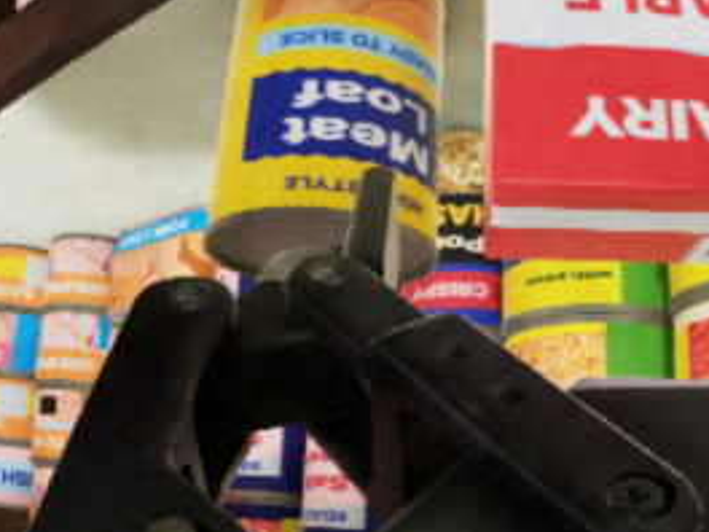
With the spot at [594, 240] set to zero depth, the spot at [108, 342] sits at 34 cm.
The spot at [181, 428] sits 10 cm from the camera.
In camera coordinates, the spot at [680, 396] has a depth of 9 cm.
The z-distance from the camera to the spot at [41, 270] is 54 cm.
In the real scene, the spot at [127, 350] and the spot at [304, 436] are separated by 29 cm, point to point.
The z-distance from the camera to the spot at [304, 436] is 38 cm.
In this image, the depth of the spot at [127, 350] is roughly 10 cm.
